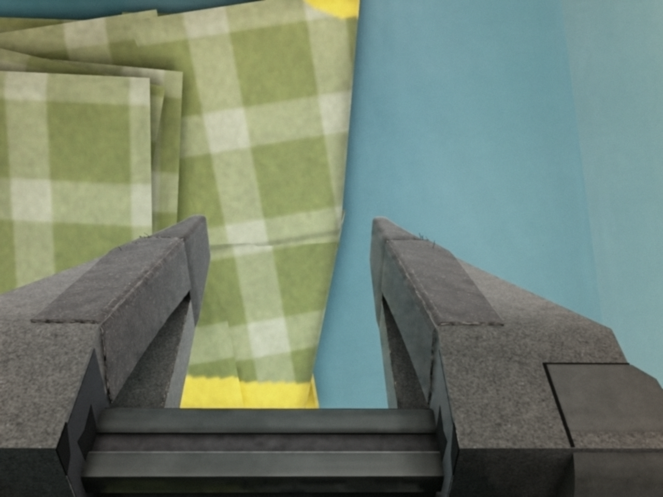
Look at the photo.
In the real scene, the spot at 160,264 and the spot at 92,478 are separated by 46 millimetres, point to point.
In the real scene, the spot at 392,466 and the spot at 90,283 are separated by 57 millimetres, point to point.
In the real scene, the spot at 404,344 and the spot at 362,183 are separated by 121 millimetres, point to point.
